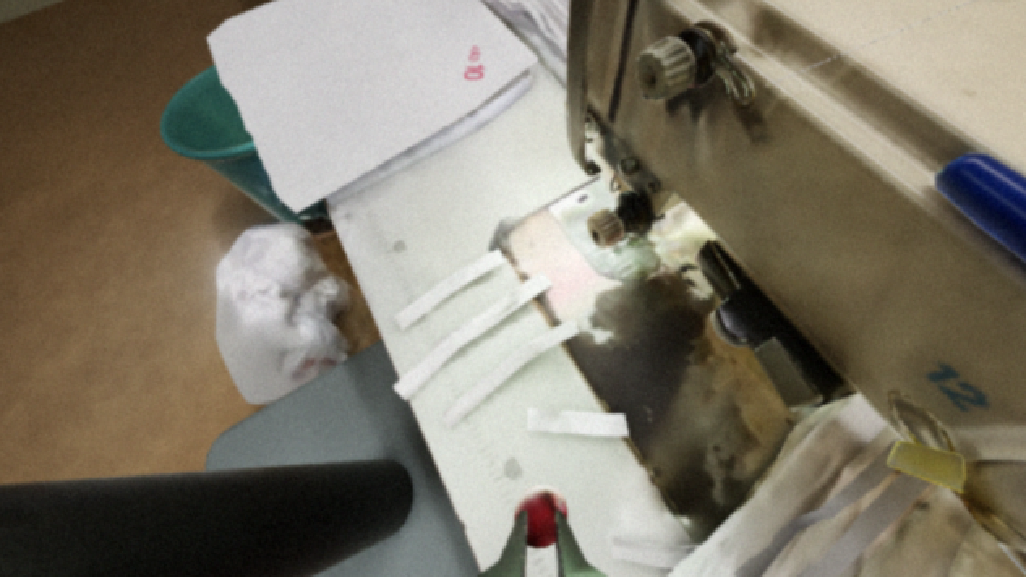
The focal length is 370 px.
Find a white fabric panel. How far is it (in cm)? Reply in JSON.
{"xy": [313, 47], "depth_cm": 42.9}
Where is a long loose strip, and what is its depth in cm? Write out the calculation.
Location: (465, 333)
Opposite edges: (396, 390), (544, 274)
Size in pixels = sqrt((544 - 396)^2 + (390 - 274)^2) = 188 px
Actual size: about 13.8 cm
Distance from the camera = focal length * actual size / size in pixels = 370 * 13.8 / 188 = 27.2 cm
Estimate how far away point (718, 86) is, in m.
0.105
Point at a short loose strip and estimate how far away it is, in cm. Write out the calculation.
Location: (440, 290)
Opposite edges: (397, 322), (500, 253)
Size in pixels = sqrt((500 - 397)^2 + (322 - 253)^2) = 124 px
Actual size: about 9.7 cm
Distance from the camera = focal length * actual size / size in pixels = 370 * 9.7 / 124 = 28.9 cm
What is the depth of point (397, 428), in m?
0.719
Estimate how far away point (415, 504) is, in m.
0.661
